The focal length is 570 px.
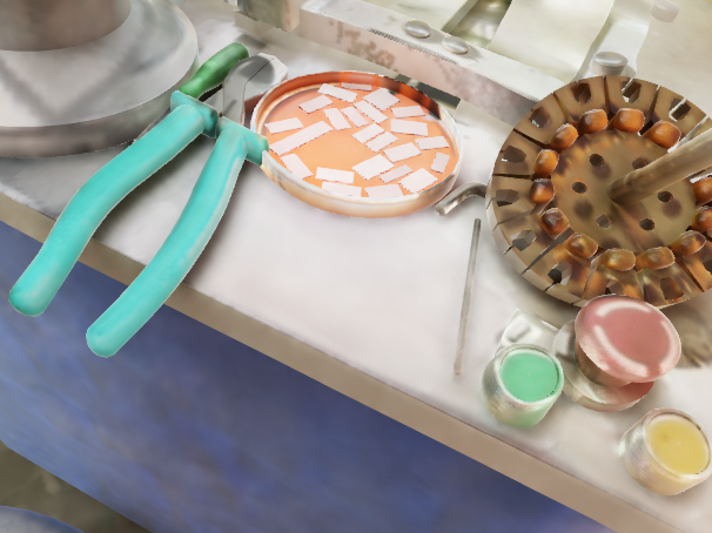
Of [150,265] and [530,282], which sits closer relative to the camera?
[150,265]

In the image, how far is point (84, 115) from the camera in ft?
0.90

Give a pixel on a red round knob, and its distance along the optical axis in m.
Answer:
(638,345), 0.203 m

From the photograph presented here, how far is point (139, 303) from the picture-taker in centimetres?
21.2

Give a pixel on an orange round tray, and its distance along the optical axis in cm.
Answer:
(350,153), 29.7 cm

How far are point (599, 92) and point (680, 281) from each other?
0.308 ft

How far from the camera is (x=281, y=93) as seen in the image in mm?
321

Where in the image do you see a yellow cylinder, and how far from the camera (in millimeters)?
[677, 456], 191 millimeters

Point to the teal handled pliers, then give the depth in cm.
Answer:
(62, 250), 22.4 cm

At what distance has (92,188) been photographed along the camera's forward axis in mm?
245

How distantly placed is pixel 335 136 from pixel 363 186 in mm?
39

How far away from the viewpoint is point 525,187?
0.25m

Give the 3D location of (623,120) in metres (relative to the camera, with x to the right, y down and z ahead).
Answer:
(0.122, -0.066, 0.255)

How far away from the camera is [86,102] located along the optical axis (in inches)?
10.83

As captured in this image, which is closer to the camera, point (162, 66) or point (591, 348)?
point (591, 348)

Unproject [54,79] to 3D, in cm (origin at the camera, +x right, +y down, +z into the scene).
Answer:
(-13.2, -8.2, 27.3)

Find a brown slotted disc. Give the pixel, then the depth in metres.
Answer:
(573, 149), 0.257 metres

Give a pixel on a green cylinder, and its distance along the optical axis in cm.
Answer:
[529,388], 20.3 cm

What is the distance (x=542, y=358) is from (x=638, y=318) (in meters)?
0.04

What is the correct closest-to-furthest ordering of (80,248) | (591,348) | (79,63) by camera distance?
(591,348) → (80,248) → (79,63)

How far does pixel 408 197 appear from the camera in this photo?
270mm

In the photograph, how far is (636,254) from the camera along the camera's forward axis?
0.25 metres

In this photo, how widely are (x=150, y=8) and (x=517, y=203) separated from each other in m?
0.22
